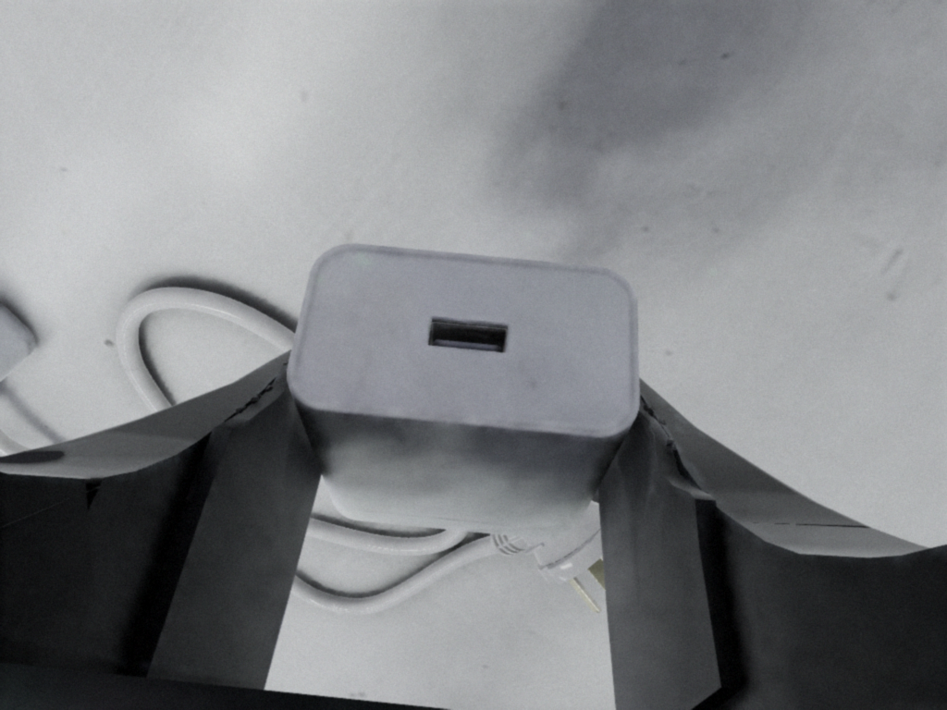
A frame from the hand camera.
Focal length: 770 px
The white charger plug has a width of 54 millimetres.
